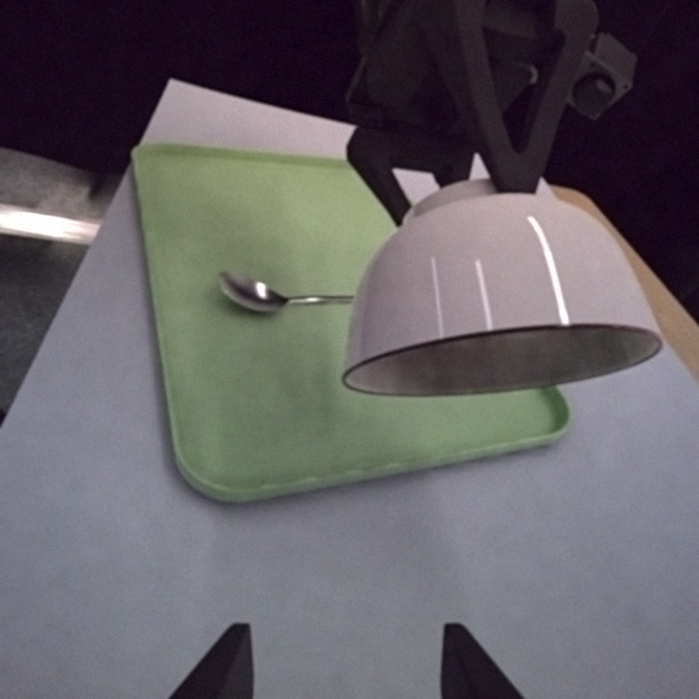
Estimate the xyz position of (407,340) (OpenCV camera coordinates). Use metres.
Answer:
(0.018, -0.003, 0.155)

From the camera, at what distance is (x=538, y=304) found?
144 mm

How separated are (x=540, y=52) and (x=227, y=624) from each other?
263 mm

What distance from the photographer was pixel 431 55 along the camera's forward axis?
0.697 ft

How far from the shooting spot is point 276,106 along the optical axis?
1393 millimetres

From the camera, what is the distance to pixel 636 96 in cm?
147.5

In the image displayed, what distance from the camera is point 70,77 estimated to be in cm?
125.3

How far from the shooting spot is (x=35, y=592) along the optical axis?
0.683 feet

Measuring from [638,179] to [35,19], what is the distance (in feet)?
5.165

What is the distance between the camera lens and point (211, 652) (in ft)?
0.239

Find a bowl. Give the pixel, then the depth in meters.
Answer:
[426,326], 0.153 meters

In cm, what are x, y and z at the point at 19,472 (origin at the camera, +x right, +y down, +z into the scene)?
(-15.6, 5.8, 24.1)

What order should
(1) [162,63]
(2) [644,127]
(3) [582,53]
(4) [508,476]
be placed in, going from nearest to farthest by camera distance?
(3) [582,53]
(4) [508,476]
(1) [162,63]
(2) [644,127]

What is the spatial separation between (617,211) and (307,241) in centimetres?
137.0

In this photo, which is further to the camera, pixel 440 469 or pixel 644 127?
pixel 644 127

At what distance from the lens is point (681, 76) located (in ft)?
4.607

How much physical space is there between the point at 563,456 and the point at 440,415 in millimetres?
87

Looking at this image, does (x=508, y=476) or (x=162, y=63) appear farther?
(x=162, y=63)

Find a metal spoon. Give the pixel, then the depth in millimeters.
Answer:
(247, 297), 363 millimeters
